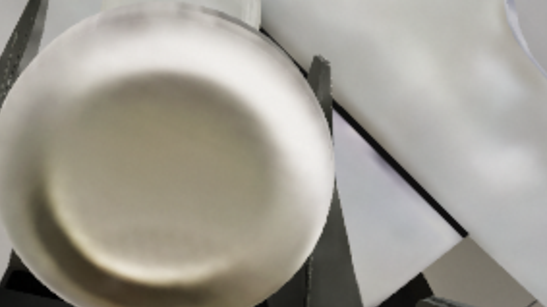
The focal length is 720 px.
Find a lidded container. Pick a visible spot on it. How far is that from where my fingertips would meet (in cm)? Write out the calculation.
Where the fingertips would meet: pixel (136, 288), depth ≈ 11.1 cm
Lidded container: pixel (213, 161), depth ≈ 13.1 cm
Ahead = object depth - fingertip depth = 13.1 - 11.1 = 2.0 cm
Right of the fingertips ≈ 1.3 cm
Down from the fingertips ≈ -1.9 cm
Distance = √(ahead² + right² + down²) = √(2.0² + 1.3² + (-1.9)²) = 3.0 cm
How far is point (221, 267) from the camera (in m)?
0.139
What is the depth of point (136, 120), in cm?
12.8
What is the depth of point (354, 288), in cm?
19.5
